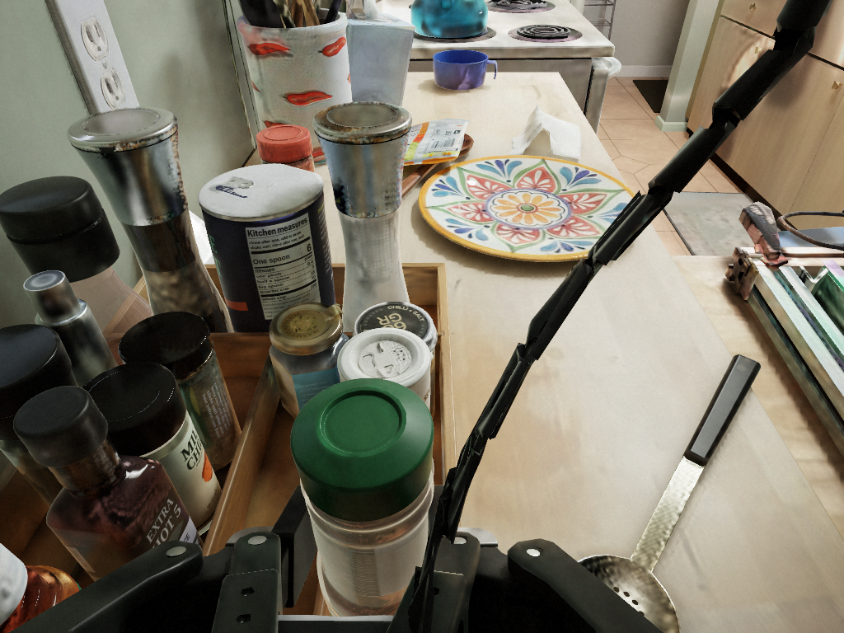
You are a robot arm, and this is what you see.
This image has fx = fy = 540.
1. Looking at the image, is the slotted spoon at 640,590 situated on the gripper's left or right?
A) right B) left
A
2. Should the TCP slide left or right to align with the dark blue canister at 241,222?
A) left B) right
A
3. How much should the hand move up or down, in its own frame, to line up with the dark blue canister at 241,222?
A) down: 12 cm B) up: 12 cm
B
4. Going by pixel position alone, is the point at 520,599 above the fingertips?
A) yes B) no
B
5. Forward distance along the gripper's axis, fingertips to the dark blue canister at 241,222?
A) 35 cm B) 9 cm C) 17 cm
C
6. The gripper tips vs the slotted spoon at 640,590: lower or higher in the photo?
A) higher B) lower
A
